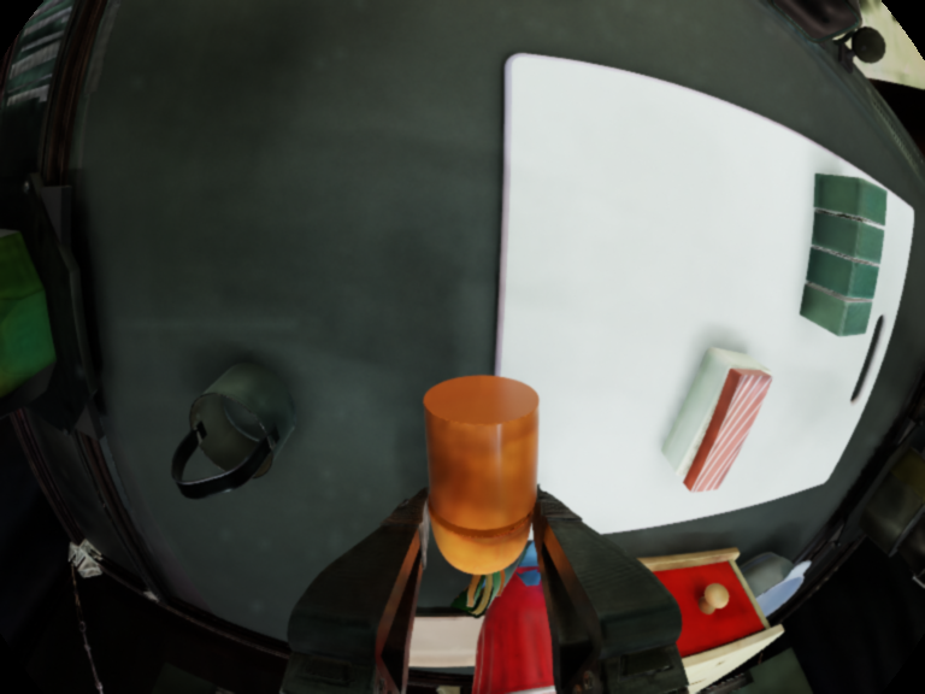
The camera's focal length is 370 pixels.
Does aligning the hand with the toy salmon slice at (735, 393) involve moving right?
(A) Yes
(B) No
A

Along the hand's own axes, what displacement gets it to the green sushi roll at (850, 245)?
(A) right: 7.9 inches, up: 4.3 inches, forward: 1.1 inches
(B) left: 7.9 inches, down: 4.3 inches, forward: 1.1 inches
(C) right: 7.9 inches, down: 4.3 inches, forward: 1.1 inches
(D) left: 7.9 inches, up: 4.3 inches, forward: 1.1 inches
A

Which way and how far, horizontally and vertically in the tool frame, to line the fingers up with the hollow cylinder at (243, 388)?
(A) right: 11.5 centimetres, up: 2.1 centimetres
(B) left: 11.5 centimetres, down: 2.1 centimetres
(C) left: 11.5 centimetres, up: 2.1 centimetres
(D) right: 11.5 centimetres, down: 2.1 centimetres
C

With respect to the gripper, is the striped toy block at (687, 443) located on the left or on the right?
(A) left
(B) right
B

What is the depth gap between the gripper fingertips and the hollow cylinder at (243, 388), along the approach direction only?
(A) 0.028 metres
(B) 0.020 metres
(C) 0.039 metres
C

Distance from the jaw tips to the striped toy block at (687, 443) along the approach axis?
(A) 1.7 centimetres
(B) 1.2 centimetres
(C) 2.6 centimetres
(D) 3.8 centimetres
D

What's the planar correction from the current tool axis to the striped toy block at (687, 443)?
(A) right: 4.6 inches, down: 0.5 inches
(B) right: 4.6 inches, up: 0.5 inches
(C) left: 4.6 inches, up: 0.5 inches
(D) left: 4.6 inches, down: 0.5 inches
A

